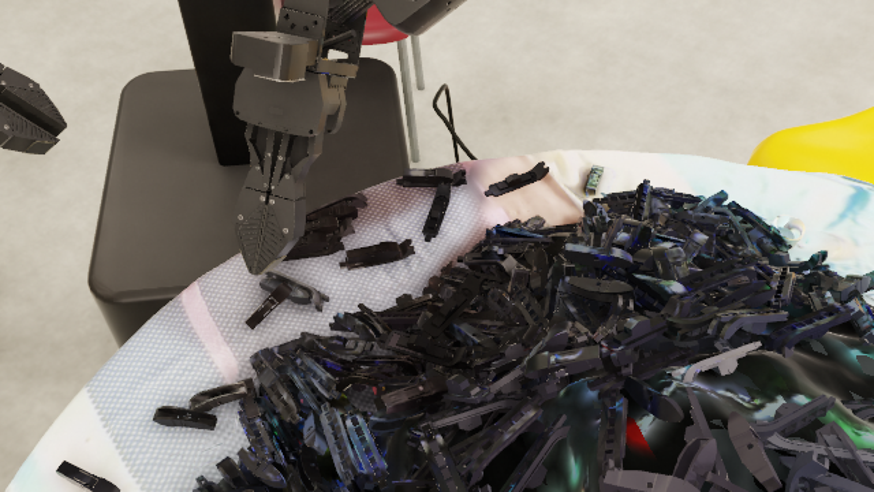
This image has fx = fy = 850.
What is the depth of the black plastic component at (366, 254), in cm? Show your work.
True size ≈ 5.2 cm
Edges: (348, 259), (399, 247)
Size in pixels = √((399 − 348)² + (259 − 247)²) = 52 px
Distance = focal length × true size ÷ size in pixels = 850 × 5.2 ÷ 52 = 85.0 cm
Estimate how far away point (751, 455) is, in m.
0.477
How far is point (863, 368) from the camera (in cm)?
59.1
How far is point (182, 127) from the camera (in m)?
1.687
